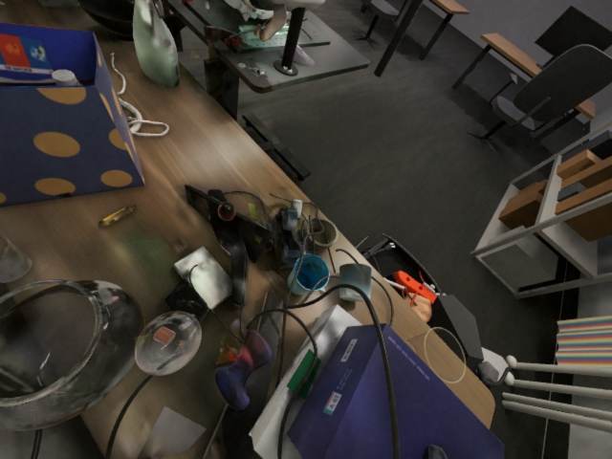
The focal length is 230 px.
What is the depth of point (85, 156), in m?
0.419
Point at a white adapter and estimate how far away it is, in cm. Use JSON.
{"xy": [209, 275], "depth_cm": 46.3}
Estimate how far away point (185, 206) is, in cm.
54.4
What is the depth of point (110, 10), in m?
0.749
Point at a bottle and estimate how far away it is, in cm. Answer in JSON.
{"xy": [149, 48], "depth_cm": 62.7}
